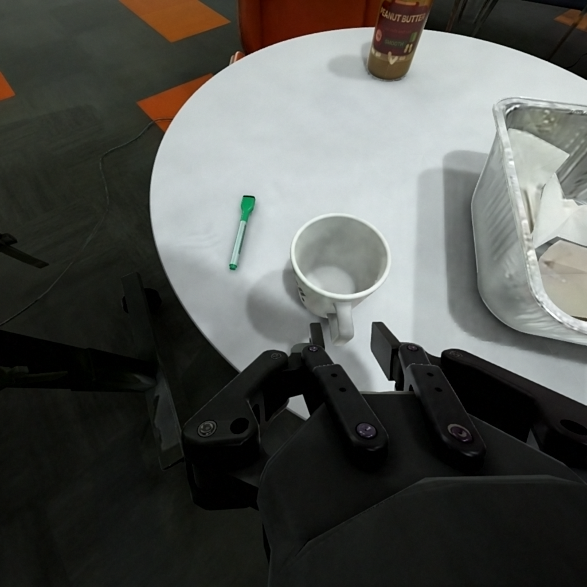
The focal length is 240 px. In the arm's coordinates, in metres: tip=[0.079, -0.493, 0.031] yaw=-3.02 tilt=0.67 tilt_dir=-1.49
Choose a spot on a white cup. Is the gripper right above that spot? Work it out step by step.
White cup: at (346, 272)
Where the gripper would land: (324, 360)
Gap right in the picture ≈ 0.032 m
Gap up in the picture ≈ 0.108 m
Picture right, in the arm's axes = (cos(yaw), sin(yaw)) = (cos(-3.02), sin(-3.02)) = (-0.993, -0.121)
Picture up, in the arm's axes = (-sin(yaw), cos(yaw)) = (0.121, -0.993)
Move = gap right × picture right + gap up × picture up = 0.032 × (-0.993, -0.121) + 0.108 × (0.121, -0.993) = (-0.019, -0.111) m
Target = tip + move = (0.079, -0.493) + (-0.019, -0.111) = (0.060, -0.604) m
Length of the move = √((-0.019)² + (-0.111)²) = 0.113 m
Lined up (within 0.02 m)? 0.113 ≥ 0.02, so no
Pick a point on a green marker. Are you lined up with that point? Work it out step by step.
Green marker: at (237, 253)
Where the gripper would land: (324, 360)
Gap right in the picture ≈ -0.110 m
Gap up in the picture ≈ 0.135 m
Picture right, in the arm's axes = (cos(yaw), sin(yaw)) = (cos(-3.02), sin(-3.02)) = (-0.993, -0.121)
Picture up, in the arm's axes = (-sin(yaw), cos(yaw)) = (0.121, -0.993)
Move = gap right × picture right + gap up × picture up = -0.110 × (-0.993, -0.121) + 0.135 × (0.121, -0.993) = (0.126, -0.121) m
Target = tip + move = (0.079, -0.493) + (0.126, -0.121) = (0.205, -0.614) m
Length of the move = √(0.126² + (-0.121)²) = 0.175 m
Lined up (within 0.02 m)? 0.175 ≥ 0.02, so no
